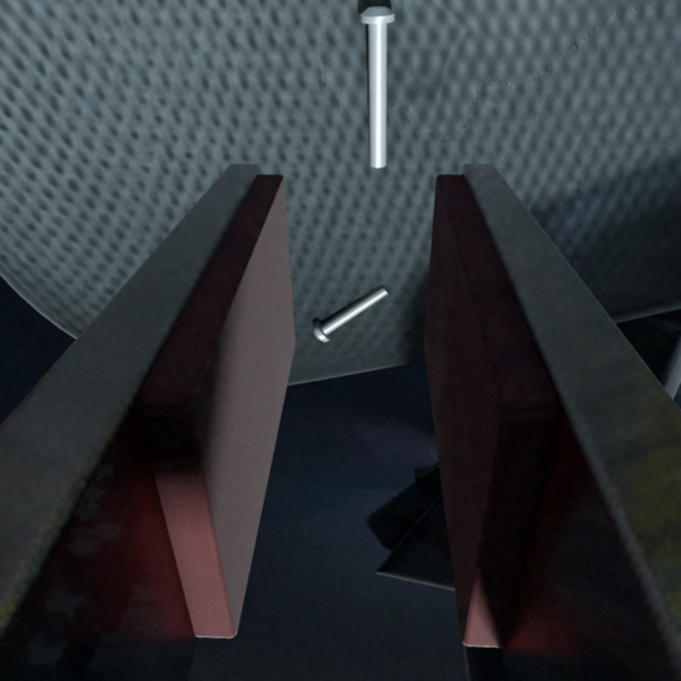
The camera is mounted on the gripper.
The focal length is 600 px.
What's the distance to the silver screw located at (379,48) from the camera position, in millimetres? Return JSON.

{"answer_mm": 134}

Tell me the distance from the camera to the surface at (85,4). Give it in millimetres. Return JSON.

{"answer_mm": 136}

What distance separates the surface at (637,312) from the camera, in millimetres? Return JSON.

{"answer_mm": 177}

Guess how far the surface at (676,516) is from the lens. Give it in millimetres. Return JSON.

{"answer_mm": 25}

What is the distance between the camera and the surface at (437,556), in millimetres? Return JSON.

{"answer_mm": 1018}

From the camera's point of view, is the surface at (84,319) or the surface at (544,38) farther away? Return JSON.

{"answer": "surface at (84,319)"}

